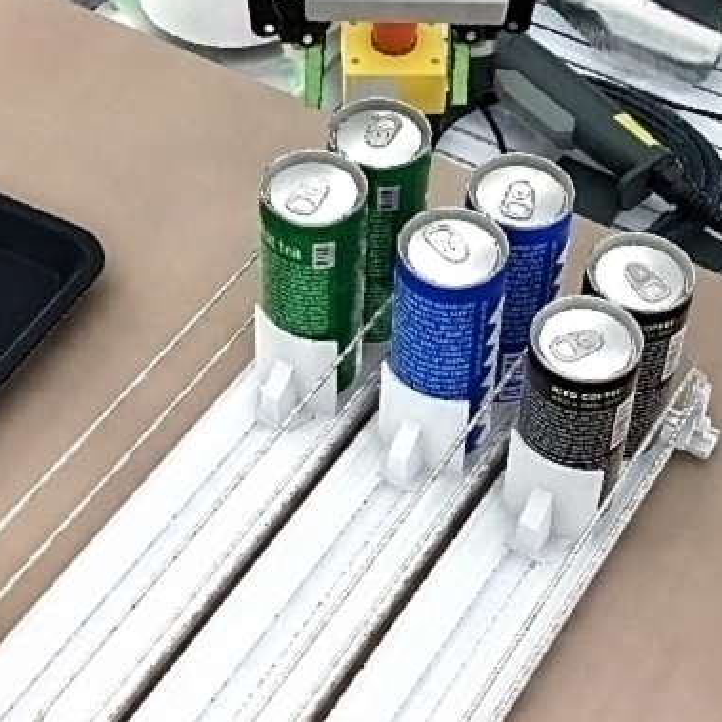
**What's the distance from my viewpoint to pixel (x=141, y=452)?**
95.7 centimetres

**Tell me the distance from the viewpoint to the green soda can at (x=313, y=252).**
87.8 centimetres

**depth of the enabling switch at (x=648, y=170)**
127.2 centimetres

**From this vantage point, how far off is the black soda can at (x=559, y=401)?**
84.2 centimetres

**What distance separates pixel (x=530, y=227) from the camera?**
86.8 centimetres

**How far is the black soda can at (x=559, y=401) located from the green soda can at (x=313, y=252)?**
13.8 centimetres

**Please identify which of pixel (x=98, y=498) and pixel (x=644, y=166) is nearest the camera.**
Pixel (x=98, y=498)

